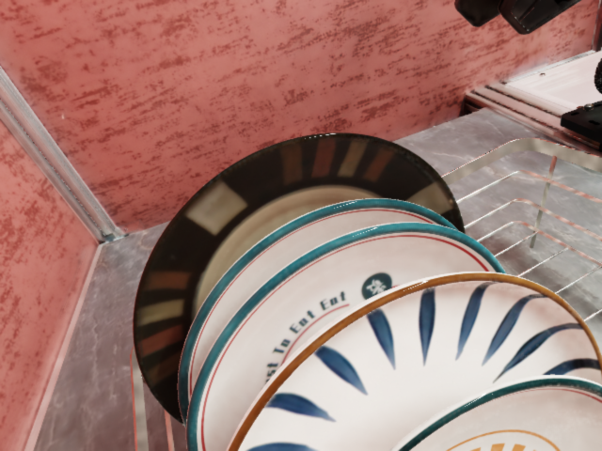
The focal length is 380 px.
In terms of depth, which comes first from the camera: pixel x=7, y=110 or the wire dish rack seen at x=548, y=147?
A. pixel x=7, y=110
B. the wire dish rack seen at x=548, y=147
B

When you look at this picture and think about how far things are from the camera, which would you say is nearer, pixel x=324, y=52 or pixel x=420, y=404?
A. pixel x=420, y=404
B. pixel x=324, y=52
A

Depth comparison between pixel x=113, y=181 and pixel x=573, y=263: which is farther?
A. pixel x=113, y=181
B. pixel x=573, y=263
A

